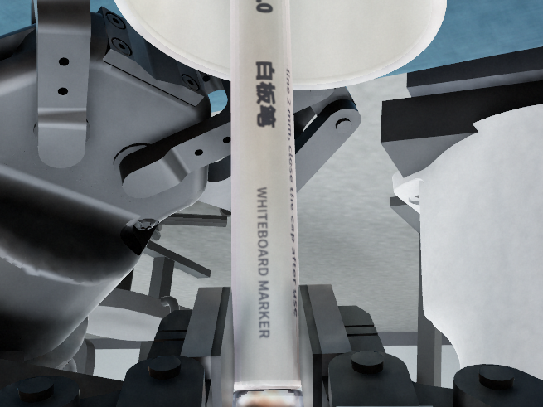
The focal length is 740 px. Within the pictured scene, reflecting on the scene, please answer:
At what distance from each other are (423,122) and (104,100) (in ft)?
0.67

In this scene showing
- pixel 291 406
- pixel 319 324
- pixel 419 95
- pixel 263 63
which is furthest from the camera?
pixel 419 95

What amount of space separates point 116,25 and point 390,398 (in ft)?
0.45

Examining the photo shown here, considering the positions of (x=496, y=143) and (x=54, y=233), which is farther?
(x=496, y=143)

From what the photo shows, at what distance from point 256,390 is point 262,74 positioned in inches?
2.86

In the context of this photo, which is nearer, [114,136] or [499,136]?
[114,136]

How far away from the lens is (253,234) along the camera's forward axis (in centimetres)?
16.4

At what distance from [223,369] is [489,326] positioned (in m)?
0.23

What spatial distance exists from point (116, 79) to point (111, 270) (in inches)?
2.32

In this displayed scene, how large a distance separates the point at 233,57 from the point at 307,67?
28mm

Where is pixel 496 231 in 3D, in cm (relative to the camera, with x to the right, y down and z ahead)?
(10.3, 1.3, 33.6)

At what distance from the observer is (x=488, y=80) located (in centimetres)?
35.0

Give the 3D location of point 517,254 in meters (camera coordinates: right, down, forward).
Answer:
(0.109, 0.022, 0.325)

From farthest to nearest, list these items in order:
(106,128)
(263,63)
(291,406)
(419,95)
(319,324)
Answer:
(419,95), (106,128), (263,63), (291,406), (319,324)

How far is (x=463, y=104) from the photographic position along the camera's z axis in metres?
0.36

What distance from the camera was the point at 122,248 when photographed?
0.746 ft

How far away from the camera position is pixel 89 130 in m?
0.20

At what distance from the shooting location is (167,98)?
0.667 feet

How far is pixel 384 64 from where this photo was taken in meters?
0.19

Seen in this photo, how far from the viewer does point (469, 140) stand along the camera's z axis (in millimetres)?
353

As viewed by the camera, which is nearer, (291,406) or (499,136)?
(291,406)

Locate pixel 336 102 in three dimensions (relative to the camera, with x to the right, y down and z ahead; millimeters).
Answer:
(20, -31, 225)

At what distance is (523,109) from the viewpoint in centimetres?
33.3
